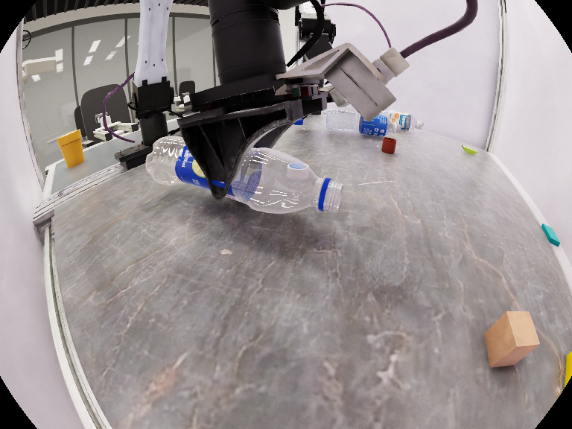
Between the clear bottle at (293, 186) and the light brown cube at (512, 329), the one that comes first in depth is the light brown cube.
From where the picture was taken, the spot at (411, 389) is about 8.5 cm away.
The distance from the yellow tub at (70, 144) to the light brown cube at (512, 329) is 83.7 cm.
